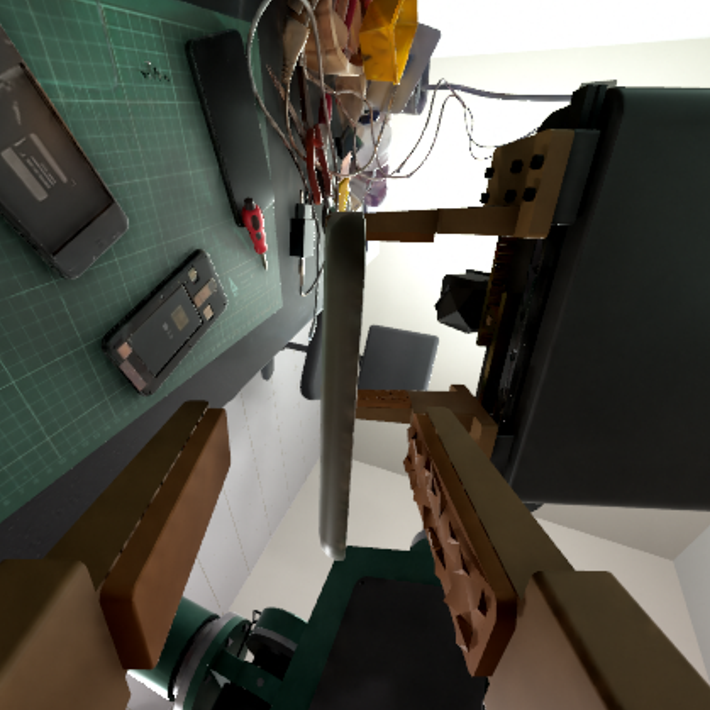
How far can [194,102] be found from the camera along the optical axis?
325mm

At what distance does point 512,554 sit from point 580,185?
11.0 cm

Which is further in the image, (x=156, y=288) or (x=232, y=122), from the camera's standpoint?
(x=232, y=122)

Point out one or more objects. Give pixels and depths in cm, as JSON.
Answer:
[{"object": "yellow box", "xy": [387, 14], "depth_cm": 48.2}, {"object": "green cutting mat", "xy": [17, 343], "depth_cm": 22.0}, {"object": "phone back cover", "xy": [343, 283], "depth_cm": 5.7}, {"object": "black open phone", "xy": [136, 371], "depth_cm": 30.1}]

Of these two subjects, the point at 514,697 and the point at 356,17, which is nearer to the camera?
the point at 514,697

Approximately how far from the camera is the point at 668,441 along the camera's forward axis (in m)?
0.14

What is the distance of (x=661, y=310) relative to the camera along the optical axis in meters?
0.12

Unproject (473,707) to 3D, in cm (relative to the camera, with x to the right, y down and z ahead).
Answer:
(8.9, 27.2, 27.3)

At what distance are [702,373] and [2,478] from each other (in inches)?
14.50

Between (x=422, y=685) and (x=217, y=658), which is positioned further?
(x=217, y=658)

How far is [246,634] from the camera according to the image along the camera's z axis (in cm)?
46.0

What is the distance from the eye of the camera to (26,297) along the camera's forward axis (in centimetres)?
22.2

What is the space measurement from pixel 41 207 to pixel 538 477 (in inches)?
12.08

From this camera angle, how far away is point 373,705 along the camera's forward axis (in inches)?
11.66

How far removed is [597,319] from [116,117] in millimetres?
322

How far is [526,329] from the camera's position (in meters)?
0.13

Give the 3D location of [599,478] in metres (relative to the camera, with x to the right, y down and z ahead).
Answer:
(0.091, 0.048, 0.145)

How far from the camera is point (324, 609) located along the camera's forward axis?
39.9 centimetres
